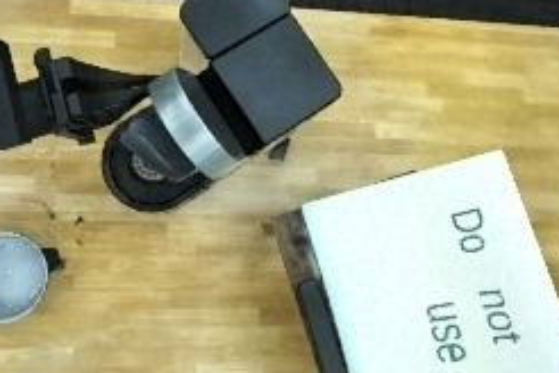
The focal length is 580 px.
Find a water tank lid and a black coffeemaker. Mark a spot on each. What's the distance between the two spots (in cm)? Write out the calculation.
Water tank lid: at (230, 14), depth ≈ 69.0 cm
Black coffeemaker: at (232, 87), depth ≈ 67.0 cm
Gap across the image ≈ 8.8 cm
Depth gap = 69.0 - 67.0 = 2.0 cm
Distance = √(gap across the image² + depth gap²) = √(8.8² + 2.0²) = 9.0 cm
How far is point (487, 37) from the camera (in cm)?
108.5
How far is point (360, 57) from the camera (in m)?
1.04
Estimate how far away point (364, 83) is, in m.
1.03
